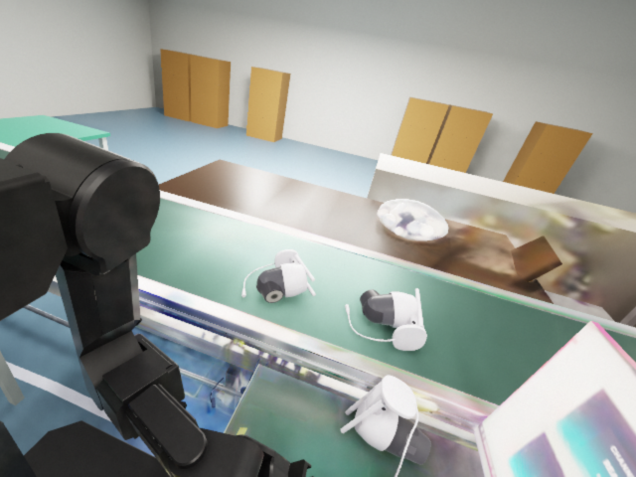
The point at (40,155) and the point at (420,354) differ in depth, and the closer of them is the point at (40,155).
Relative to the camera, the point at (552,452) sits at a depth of forty-four centimetres.
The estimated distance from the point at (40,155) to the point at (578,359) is seventy-two centimetres.
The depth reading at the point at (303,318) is seventy-two centimetres.
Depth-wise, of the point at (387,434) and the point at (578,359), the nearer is the point at (578,359).
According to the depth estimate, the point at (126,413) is forty-one centimetres from the camera.
